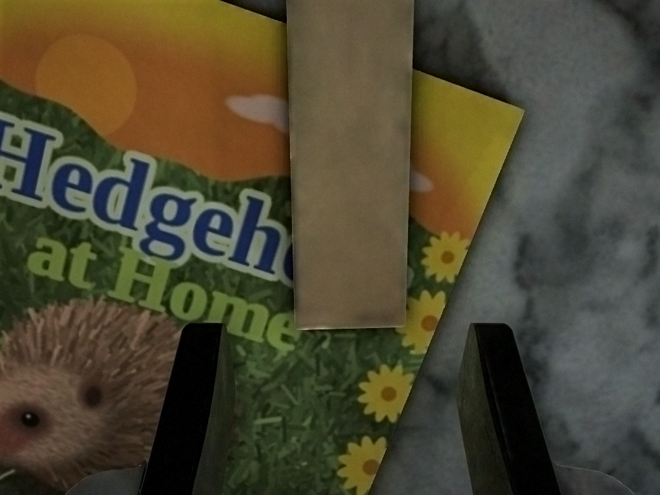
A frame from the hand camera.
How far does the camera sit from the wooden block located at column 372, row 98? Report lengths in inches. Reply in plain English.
From where the picture was taken, the wooden block located at column 372, row 98 is about 5 in away.
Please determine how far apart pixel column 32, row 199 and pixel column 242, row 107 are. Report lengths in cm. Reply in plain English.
The 3D distance between pixel column 32, row 199 and pixel column 242, row 107 comes to 5 cm.
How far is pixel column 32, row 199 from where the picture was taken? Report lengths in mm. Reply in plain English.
Relative to the camera, pixel column 32, row 199 sits at a depth of 149 mm.
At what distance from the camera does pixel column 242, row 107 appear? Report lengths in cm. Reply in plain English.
Pixel column 242, row 107 is at a depth of 14 cm.
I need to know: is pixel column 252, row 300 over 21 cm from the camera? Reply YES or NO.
NO.
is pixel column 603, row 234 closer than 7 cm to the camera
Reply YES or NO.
NO.
